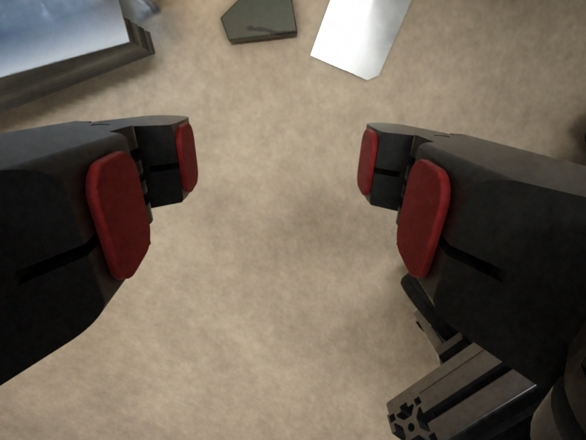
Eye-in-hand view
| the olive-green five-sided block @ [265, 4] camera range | 329 mm |
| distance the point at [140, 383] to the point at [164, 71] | 605 mm |
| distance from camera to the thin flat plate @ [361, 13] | 336 mm |
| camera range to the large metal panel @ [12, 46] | 289 mm |
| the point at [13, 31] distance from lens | 286 mm |
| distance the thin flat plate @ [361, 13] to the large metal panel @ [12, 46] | 403 mm |
